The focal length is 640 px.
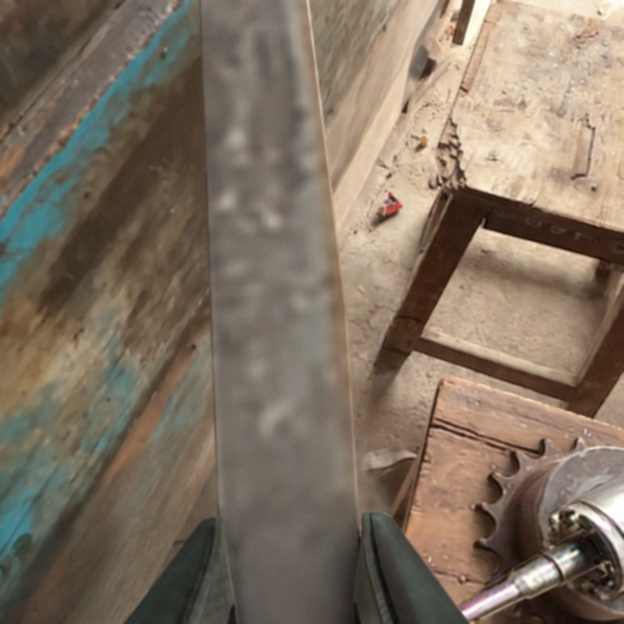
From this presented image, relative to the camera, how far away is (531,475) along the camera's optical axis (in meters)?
0.47

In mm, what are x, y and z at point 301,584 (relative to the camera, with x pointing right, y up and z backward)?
(-2, -40, -94)

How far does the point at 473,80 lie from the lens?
0.69m

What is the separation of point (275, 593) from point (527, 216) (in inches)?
23.15

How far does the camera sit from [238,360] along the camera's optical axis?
10.3cm

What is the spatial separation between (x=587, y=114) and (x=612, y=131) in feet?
0.10

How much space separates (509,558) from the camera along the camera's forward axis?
44.2 centimetres

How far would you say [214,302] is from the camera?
106mm

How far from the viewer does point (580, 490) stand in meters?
0.40

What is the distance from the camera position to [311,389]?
0.10 m

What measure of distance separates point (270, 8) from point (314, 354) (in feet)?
0.22

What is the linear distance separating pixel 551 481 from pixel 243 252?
1.184 ft

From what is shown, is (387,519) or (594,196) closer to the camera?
(387,519)

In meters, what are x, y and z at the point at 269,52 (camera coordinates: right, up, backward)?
(-0.008, 0.048, -0.118)

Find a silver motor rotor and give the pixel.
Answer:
(595, 544)

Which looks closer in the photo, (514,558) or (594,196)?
(514,558)

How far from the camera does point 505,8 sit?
74.0 cm

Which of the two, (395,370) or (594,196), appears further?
(395,370)

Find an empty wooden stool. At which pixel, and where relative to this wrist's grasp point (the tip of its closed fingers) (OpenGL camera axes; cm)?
[528,177], offset (21.5, 16.7, -52.9)
